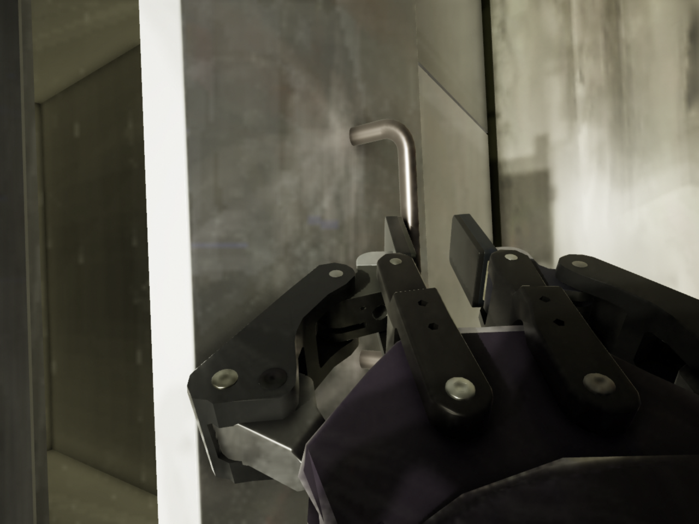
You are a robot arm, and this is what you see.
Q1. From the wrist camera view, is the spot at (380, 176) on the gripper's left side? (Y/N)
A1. Y

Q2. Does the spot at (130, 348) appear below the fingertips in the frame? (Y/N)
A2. Y

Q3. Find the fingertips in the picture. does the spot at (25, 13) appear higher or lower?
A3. Higher

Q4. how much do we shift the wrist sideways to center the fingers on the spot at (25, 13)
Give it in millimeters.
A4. 170 mm left

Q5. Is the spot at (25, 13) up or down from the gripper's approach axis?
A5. Up

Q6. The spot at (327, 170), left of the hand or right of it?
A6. Left

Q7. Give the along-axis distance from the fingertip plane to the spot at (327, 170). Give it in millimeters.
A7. 6 mm

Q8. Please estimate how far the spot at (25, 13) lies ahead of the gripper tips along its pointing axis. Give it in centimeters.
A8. 5.3 cm

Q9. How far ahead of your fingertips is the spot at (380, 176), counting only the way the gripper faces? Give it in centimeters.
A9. 4.2 cm

